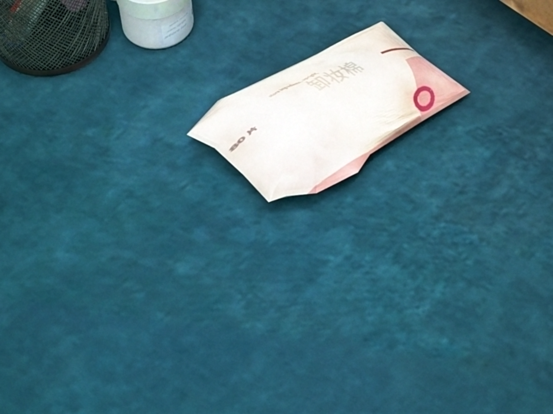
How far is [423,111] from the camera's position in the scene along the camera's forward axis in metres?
0.946

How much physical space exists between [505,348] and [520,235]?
8.5 cm

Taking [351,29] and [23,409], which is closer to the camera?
[23,409]

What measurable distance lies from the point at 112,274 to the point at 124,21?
20.3 cm

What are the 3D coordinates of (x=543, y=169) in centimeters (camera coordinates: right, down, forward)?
(17.2, -2.4, 93.3)

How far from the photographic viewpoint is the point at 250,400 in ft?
2.741

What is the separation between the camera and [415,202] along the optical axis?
3.019 feet

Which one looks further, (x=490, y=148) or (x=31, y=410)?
(x=490, y=148)

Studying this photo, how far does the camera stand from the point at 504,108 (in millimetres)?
966

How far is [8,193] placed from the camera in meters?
0.938

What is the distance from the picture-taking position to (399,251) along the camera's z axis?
2.944 ft

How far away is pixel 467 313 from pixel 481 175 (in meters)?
0.108

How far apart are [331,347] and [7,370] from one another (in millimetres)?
192

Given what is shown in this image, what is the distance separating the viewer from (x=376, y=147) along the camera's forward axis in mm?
927

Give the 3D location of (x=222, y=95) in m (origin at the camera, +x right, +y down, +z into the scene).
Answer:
(-0.037, -0.076, 0.984)

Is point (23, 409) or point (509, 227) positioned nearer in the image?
point (23, 409)

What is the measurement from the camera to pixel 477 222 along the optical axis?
908 mm
